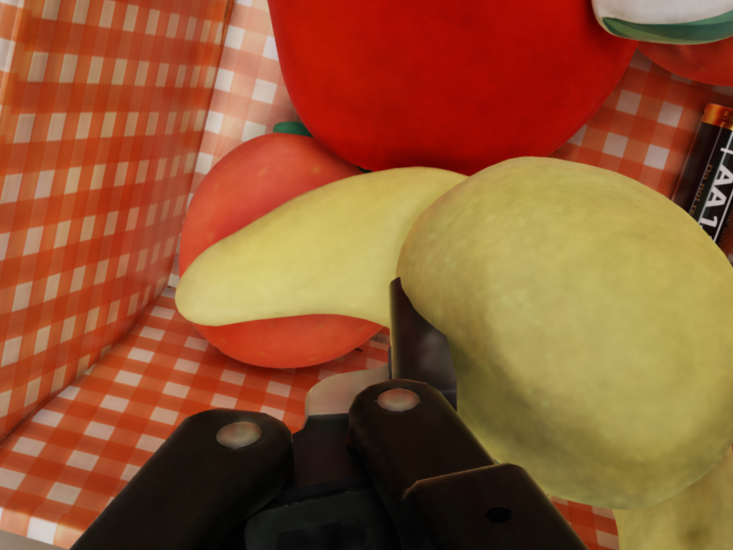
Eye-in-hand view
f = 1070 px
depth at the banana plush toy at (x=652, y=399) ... 12.7 centimetres
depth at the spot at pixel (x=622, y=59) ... 20.7 centimetres
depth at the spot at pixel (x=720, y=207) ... 25.4 centimetres
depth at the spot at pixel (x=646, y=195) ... 14.7 centimetres
